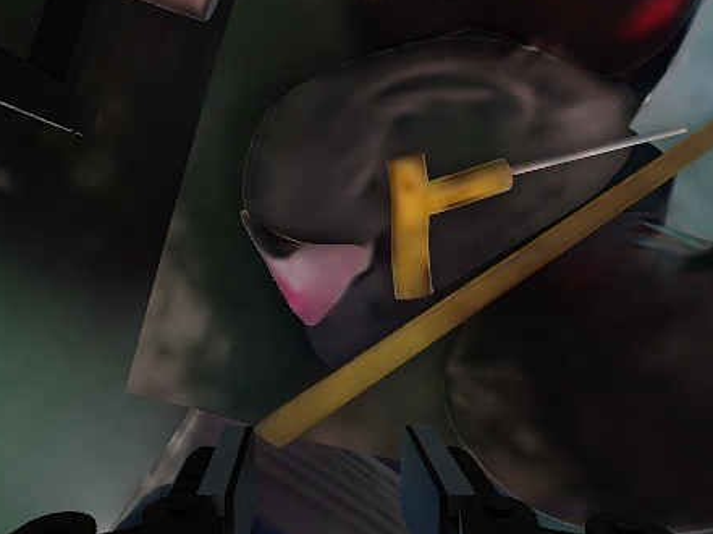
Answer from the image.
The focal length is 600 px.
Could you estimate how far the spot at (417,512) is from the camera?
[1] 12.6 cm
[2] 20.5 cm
[1]

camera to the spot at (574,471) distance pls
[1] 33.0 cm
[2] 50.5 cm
[1]

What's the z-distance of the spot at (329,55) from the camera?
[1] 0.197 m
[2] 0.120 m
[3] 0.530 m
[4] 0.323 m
[4]

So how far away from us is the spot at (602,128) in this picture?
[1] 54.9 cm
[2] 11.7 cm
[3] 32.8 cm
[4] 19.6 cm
[3]

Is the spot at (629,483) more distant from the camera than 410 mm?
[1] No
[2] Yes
[1]

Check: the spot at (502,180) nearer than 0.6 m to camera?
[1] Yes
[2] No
[1]

